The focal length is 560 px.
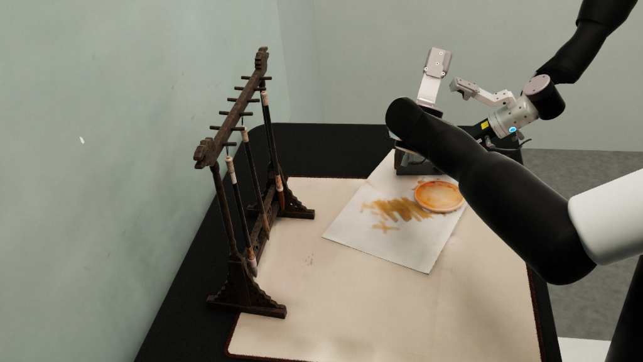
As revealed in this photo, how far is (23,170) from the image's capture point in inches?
27.41

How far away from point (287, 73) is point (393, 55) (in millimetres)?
646

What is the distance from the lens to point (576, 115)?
243.2 centimetres

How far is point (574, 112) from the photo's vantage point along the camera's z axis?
2.42m

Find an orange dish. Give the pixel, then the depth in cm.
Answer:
[432, 191], 120.2 cm

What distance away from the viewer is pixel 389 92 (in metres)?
2.52

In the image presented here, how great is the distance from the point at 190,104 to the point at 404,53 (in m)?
1.43

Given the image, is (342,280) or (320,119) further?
(320,119)

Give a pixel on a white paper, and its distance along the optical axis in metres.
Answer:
[384,226], 1.136 metres

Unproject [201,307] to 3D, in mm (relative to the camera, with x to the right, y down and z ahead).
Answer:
(-216, 228, 1011)

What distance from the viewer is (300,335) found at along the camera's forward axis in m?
0.94

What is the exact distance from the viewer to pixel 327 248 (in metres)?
1.10

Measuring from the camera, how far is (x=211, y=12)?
49.80 inches

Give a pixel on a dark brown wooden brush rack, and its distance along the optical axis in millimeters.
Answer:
(242,280), 937 millimeters

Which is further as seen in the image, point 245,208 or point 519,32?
point 519,32

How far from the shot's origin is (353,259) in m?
1.07

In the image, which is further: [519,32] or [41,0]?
[519,32]

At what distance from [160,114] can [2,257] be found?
17.35 inches

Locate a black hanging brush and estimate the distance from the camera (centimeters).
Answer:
(264, 217), 100.3 centimeters

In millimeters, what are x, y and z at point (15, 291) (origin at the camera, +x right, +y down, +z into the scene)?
(-377, 137, 691)

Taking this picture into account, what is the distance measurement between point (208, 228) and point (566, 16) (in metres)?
1.73
